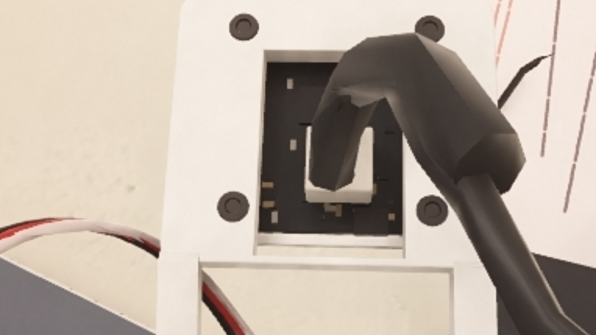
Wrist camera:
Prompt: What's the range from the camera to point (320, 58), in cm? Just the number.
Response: 12.6

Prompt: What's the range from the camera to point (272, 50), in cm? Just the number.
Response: 12.4

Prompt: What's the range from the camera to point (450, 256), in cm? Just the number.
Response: 11.3

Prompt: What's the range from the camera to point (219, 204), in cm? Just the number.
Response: 11.6

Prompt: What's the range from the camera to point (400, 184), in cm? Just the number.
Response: 12.2

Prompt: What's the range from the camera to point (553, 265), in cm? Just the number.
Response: 31.0

